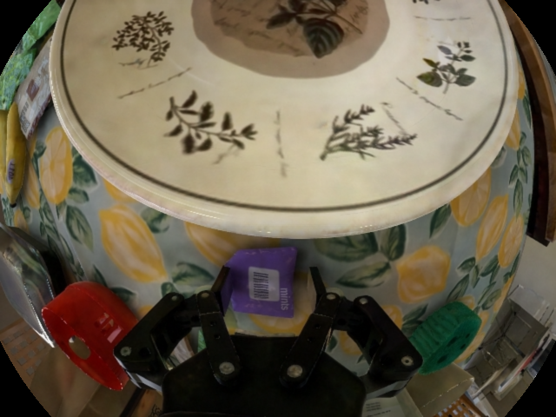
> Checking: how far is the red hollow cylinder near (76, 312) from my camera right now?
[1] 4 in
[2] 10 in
1
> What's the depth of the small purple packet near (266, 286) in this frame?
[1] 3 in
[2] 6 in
2
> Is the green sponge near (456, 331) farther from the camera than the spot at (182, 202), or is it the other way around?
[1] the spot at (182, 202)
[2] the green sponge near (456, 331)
2
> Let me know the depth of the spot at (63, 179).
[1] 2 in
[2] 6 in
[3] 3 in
2
